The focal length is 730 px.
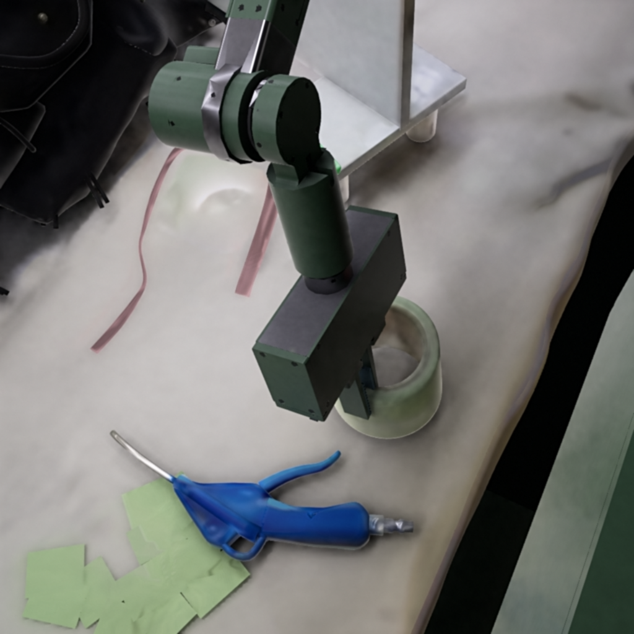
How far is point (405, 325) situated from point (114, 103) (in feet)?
1.353

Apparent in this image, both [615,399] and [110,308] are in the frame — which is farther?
[110,308]

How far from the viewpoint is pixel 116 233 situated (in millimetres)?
831

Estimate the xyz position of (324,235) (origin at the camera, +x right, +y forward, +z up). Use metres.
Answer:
(0.005, 0.470, 0.053)

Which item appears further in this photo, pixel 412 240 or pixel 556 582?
pixel 412 240

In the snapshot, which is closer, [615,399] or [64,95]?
[615,399]

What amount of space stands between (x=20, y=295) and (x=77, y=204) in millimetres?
133

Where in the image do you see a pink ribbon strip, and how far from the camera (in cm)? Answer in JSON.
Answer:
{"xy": [259, 251], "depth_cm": 78.8}

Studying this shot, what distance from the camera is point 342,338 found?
0.521m

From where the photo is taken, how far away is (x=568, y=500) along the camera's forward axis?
29.6 cm

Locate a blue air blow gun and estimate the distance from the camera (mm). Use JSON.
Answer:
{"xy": [243, 510], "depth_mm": 633}

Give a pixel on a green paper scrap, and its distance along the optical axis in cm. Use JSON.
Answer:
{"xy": [119, 621], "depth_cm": 61.1}

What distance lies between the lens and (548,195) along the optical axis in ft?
2.706

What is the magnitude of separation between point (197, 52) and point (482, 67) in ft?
1.909

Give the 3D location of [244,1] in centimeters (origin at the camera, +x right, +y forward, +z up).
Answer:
(-4.3, 43.0, 18.7)

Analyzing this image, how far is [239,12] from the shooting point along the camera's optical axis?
43.1cm

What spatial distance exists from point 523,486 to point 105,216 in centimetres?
96.0

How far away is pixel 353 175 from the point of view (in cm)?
85.6

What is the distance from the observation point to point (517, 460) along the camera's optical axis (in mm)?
1428

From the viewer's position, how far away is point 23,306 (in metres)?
0.785
